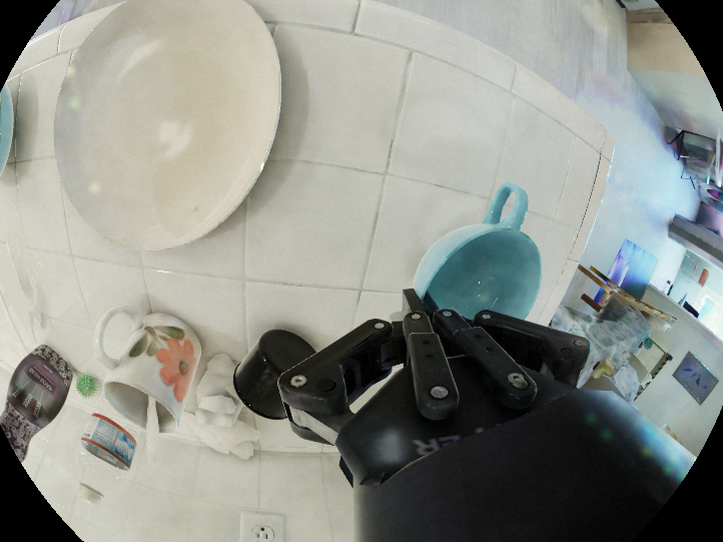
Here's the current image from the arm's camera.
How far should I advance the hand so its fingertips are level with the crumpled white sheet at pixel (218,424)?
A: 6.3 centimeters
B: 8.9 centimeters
A
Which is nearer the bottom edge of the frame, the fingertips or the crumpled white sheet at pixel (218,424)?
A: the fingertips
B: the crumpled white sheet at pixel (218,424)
B
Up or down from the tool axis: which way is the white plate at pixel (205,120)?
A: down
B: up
B
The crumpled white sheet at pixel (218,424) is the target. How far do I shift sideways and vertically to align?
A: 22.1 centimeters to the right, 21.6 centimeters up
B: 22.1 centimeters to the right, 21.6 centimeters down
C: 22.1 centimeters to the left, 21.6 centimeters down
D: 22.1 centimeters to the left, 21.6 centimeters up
C
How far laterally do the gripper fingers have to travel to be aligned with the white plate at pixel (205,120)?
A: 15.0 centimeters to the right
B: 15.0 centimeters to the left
B
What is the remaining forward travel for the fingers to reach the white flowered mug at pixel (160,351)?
1.1 centimeters.
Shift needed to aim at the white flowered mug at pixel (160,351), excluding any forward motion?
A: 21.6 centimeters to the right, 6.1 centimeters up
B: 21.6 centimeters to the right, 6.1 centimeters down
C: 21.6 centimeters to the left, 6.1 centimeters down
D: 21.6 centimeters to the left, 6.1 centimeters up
C
